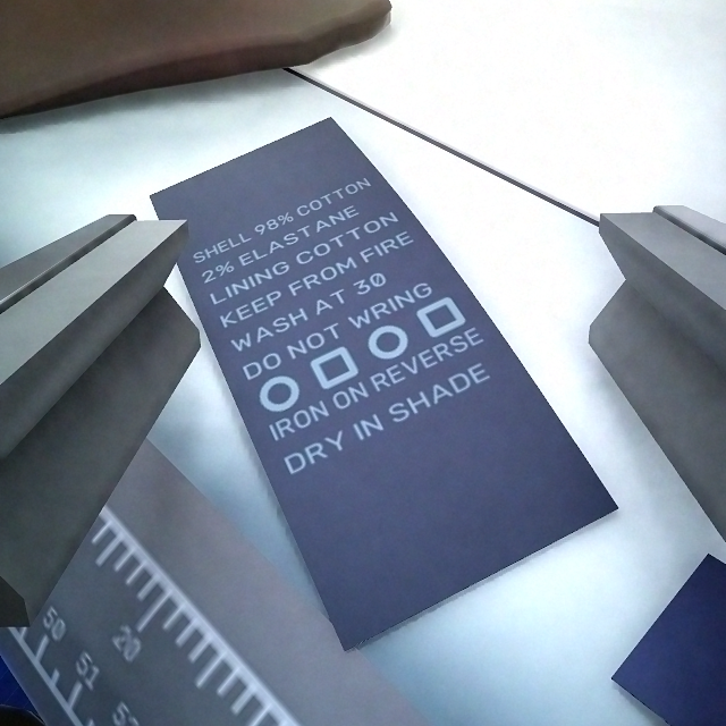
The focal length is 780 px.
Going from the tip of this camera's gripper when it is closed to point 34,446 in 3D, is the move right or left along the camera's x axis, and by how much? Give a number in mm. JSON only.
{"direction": "left", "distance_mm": 34}

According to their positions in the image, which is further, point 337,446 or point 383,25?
point 383,25

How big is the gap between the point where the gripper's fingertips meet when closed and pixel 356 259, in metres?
0.012

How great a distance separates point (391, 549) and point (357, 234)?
2.17 inches

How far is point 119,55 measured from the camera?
0.562 ft

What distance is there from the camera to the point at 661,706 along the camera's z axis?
87mm

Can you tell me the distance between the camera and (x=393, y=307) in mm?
121

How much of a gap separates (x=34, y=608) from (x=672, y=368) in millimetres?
69

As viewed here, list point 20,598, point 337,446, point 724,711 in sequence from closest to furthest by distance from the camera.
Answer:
point 20,598 → point 724,711 → point 337,446

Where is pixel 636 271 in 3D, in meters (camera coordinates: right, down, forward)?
(0.034, -0.011, 0.095)

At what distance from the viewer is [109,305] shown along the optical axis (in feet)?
0.258

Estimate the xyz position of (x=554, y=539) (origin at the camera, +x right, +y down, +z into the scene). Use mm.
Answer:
(25, 23, 101)

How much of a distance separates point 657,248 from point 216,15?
12.0 cm

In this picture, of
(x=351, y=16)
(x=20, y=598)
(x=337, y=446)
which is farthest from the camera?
(x=351, y=16)

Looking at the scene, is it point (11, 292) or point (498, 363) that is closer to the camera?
point (11, 292)

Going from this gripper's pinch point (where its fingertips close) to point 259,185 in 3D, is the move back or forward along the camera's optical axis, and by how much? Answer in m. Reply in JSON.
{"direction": "forward", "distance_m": 0.029}

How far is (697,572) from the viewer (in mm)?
95

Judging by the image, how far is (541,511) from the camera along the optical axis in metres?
0.103

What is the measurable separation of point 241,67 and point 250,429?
0.305 ft

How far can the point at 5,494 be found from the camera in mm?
64

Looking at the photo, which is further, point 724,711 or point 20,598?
point 724,711

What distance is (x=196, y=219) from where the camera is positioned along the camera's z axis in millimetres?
145

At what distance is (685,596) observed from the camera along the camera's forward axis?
0.094 m

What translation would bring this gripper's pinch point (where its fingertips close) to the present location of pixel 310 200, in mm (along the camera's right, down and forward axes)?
(-14, -16, 23)

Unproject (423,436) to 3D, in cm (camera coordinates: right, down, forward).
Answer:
(0.9, 1.0, 11.0)

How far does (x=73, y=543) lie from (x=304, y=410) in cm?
4.9
